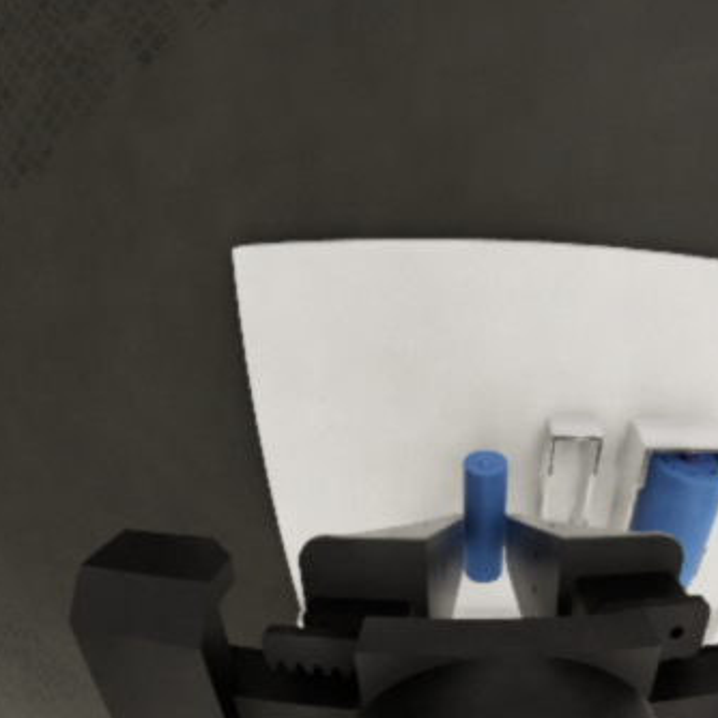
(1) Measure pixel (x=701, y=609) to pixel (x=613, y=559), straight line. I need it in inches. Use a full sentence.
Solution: The straight-line distance between pixel (x=701, y=609) and pixel (x=613, y=559) is 1 in.
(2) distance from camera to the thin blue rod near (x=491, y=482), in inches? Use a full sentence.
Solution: The thin blue rod near (x=491, y=482) has a depth from the camera of 6 in.
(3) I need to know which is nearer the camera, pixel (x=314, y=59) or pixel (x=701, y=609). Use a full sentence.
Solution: Of pixel (x=314, y=59) and pixel (x=701, y=609), the shallower in depth is pixel (x=701, y=609).
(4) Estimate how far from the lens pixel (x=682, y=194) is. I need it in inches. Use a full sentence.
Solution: In this image, the depth of pixel (x=682, y=194) is roughly 6 in.
